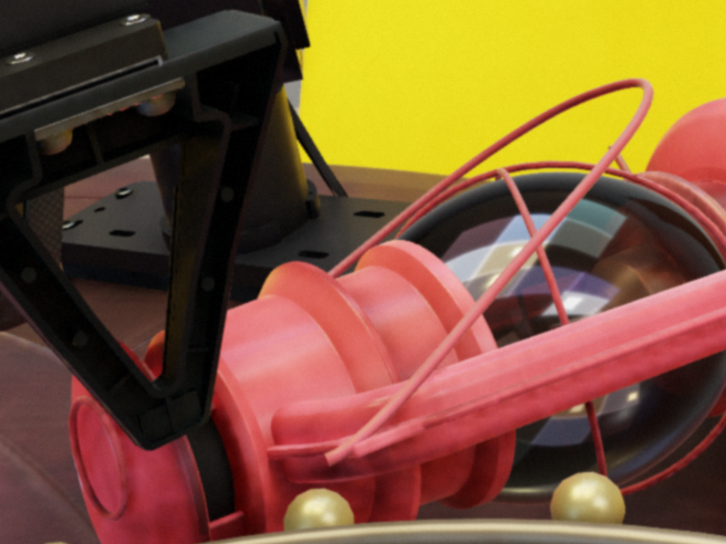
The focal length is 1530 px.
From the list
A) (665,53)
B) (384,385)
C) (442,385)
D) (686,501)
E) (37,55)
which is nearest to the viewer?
(37,55)

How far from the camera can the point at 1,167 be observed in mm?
256

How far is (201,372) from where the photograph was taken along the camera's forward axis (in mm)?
294

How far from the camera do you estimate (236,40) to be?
0.256 metres

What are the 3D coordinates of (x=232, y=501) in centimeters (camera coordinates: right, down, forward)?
(-2.9, 5.1, 33.9)

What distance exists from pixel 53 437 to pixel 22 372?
54 millimetres

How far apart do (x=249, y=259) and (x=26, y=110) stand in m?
0.390

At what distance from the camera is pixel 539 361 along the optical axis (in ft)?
1.064

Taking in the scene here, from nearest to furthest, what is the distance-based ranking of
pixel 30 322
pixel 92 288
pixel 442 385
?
pixel 30 322 → pixel 442 385 → pixel 92 288

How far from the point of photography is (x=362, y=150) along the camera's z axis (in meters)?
0.999

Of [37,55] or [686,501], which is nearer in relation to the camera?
[37,55]

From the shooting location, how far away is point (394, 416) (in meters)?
0.312

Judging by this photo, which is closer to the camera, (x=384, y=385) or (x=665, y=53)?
(x=384, y=385)

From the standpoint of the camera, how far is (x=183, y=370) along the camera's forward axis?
288 mm

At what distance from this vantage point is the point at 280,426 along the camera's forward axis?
1.080 ft

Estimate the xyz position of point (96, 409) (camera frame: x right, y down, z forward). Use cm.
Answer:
(-5.7, 3.0, 33.1)

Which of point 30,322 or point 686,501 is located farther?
point 686,501

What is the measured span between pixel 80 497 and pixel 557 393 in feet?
0.519

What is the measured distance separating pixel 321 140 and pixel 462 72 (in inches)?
5.05

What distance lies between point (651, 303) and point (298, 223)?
327mm

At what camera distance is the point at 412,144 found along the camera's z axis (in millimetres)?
970

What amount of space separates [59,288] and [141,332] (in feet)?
1.204

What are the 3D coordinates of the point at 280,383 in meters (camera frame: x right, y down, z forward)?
(-0.018, 0.024, 0.337)
